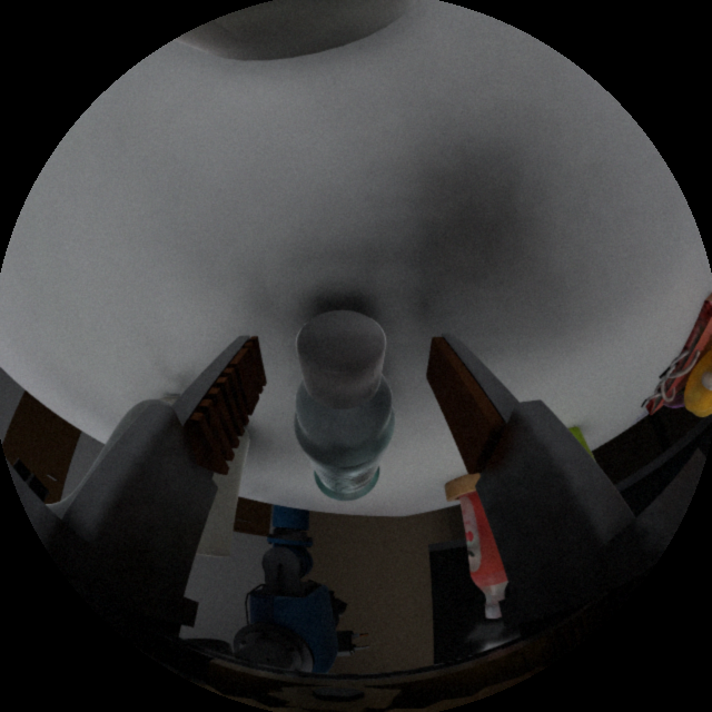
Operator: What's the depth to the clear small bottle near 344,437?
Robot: 3.2in
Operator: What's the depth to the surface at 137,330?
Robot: 3.5in
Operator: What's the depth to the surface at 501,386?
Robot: 1.8in
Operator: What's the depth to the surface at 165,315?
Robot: 3.3in
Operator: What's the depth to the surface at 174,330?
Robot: 3.6in
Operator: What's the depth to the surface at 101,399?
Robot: 5.6in
